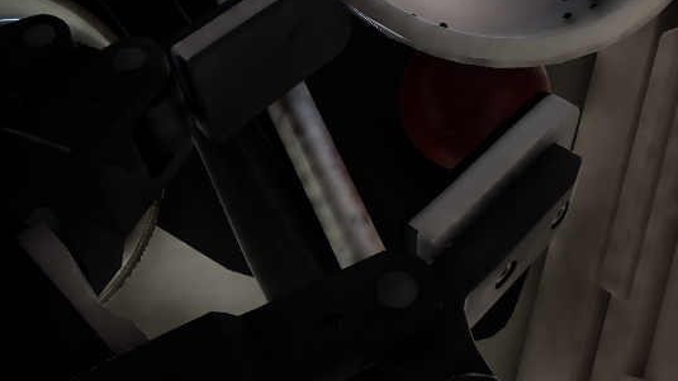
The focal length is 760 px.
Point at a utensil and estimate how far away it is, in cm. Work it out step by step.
Pixel: (344, 228)
Opposite edges: (303, 184), (344, 165)
Span in the image = √((344 − 303)² + (184 − 165)²) = 45 px
True span ≈ 1.0 cm
Distance from the camera = focal length × true span ÷ span in the image = 760 × 1.0 ÷ 45 = 16.9 cm
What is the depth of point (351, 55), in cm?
21.3
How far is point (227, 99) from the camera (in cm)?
13.7
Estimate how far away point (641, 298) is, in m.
0.16
